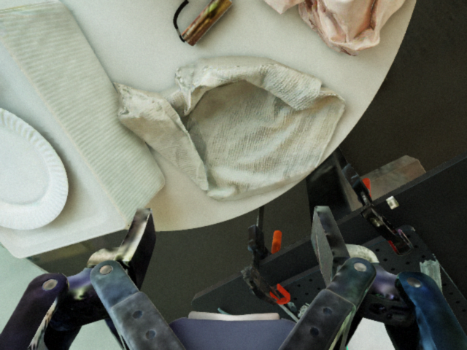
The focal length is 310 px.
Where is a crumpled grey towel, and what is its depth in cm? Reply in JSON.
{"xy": [254, 118], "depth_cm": 55.2}
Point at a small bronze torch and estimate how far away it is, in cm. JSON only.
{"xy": [198, 28], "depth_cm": 47.9}
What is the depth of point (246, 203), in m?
0.656
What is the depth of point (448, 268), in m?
0.527
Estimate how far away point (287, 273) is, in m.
0.580
